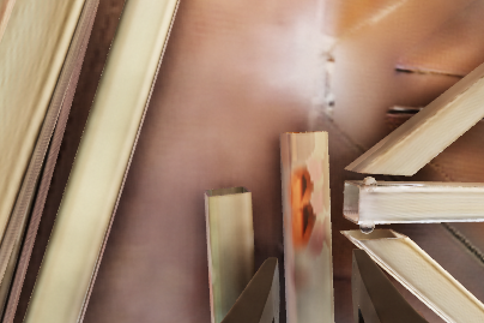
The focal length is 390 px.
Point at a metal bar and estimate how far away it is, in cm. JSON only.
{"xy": [310, 243], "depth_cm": 11.4}
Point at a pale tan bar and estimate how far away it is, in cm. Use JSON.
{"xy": [22, 113], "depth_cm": 8.0}
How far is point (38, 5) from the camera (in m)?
0.081
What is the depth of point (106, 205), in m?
0.096
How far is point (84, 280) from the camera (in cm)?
9.5
